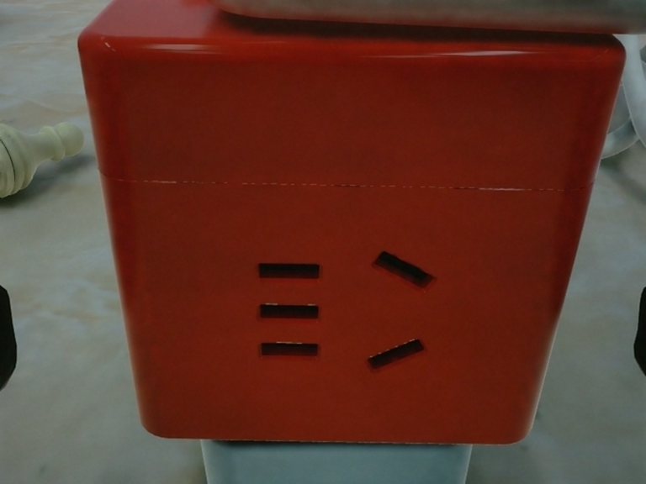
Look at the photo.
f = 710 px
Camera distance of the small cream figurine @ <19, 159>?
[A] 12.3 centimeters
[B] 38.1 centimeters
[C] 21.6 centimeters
C
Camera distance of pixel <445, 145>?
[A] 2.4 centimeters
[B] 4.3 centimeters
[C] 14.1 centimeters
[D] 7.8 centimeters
D
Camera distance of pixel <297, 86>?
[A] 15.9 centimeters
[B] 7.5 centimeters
B
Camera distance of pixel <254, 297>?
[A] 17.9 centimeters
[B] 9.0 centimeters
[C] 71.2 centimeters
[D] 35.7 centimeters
B
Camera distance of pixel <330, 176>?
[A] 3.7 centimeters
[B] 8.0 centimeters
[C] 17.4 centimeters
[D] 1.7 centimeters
B
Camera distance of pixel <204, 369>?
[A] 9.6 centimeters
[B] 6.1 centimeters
A
